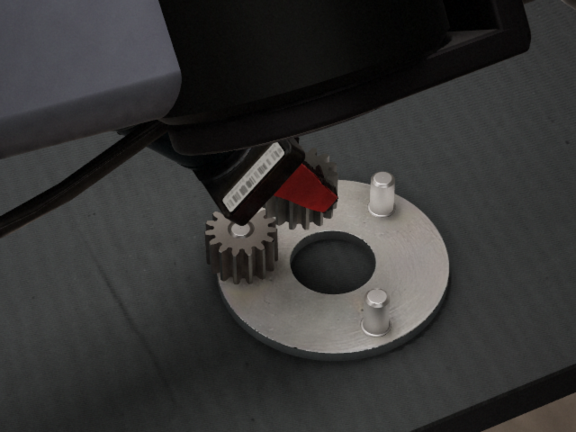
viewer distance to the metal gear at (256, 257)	91.0 centimeters
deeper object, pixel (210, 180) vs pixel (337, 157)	Pixel (337, 157)
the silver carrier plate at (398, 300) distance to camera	90.9 centimeters
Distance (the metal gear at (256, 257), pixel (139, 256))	7.8 centimeters
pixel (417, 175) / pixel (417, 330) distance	13.0 centimeters
